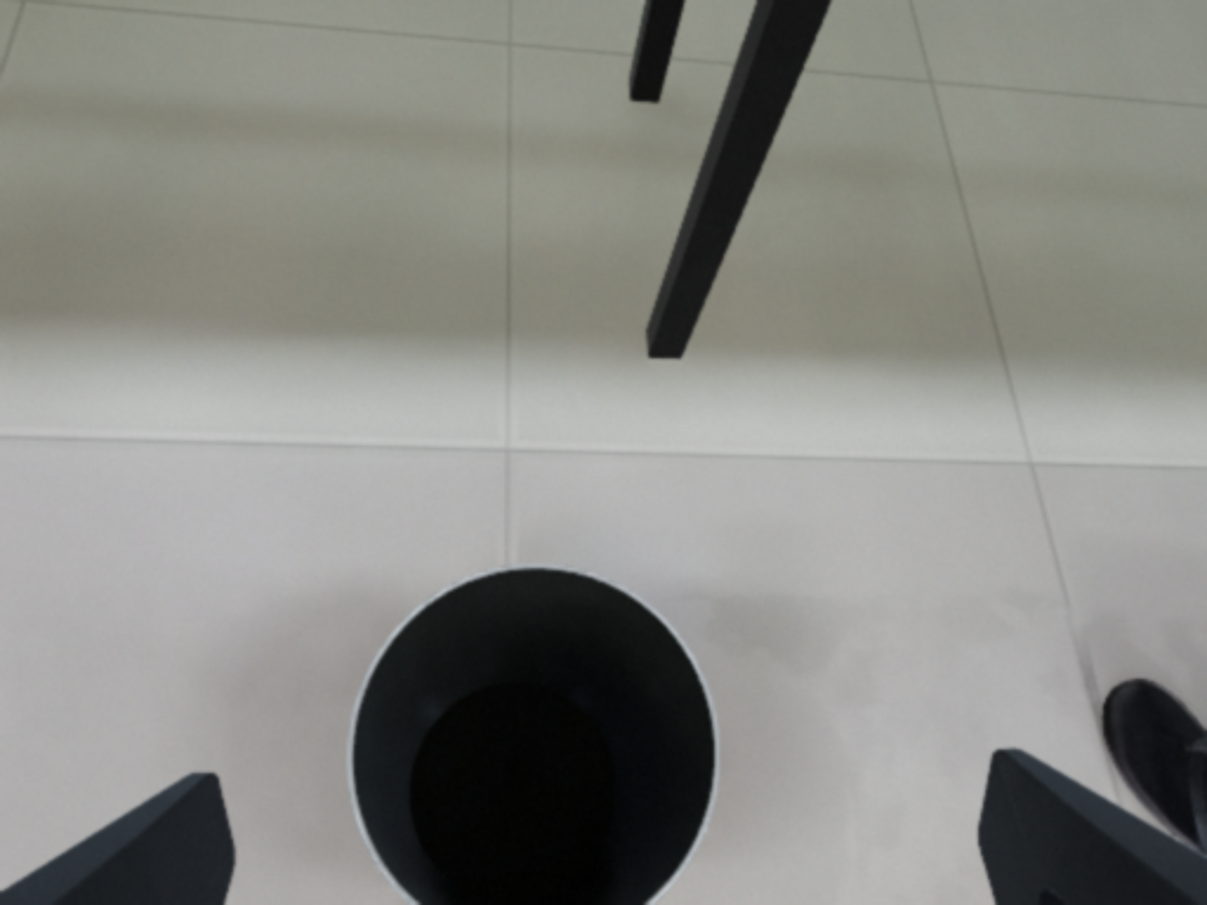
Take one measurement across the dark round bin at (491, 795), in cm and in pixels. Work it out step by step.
Physical size ≈ 24.4 cm
Edge pixels: (348, 734), (719, 734)
Size in the image = 719 − 348 = 371 px
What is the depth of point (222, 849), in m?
0.11
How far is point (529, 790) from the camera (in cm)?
84.3
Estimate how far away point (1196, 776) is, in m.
0.90
